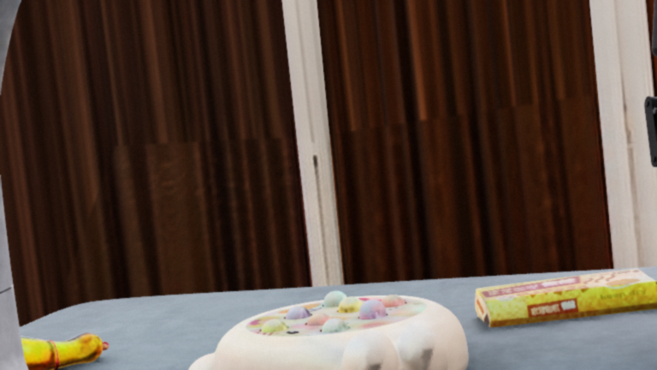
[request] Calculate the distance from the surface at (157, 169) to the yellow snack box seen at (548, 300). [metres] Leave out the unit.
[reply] 0.91
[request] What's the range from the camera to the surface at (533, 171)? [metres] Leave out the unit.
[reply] 1.78
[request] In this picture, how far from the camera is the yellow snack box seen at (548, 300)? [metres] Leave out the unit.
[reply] 1.25
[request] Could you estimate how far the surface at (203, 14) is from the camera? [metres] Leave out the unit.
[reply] 2.04
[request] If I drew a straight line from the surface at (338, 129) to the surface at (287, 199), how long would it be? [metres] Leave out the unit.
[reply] 0.13
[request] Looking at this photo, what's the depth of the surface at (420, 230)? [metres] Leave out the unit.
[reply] 1.95
